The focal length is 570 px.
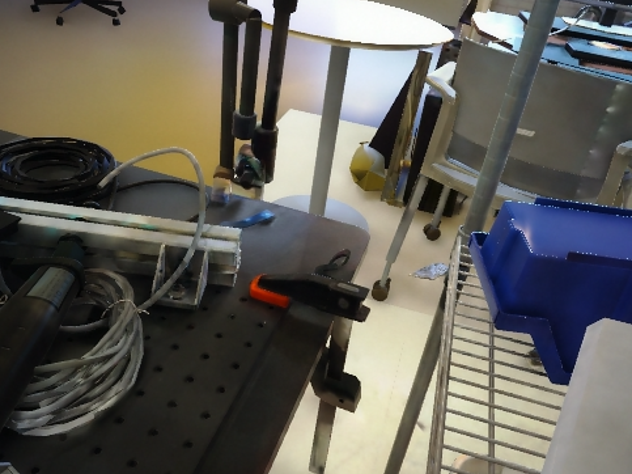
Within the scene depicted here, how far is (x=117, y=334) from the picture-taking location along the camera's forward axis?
0.424 metres

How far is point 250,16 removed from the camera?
58.2 cm

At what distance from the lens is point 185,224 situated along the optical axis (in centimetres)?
52.2

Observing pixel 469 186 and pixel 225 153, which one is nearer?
pixel 225 153

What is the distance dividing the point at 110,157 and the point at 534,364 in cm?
132.8

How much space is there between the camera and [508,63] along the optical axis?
1.389 meters

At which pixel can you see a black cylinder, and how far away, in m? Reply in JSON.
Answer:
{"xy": [33, 334], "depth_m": 0.397}

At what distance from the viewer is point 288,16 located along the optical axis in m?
0.590

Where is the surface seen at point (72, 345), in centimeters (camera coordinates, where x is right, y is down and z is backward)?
(-18.5, 8.2, -43.7)

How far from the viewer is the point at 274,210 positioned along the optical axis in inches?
26.27

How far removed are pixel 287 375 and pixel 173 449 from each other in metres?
0.112

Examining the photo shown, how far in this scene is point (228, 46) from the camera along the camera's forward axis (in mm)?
628

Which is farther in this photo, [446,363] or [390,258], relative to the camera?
[390,258]

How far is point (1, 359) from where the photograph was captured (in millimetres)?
370

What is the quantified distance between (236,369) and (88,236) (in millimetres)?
180

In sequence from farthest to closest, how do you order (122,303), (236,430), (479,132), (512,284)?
(479,132) > (512,284) > (122,303) > (236,430)

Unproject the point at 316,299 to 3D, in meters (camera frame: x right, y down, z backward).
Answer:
(0.000, 0.054, -0.496)

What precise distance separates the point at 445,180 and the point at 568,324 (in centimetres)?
113.1
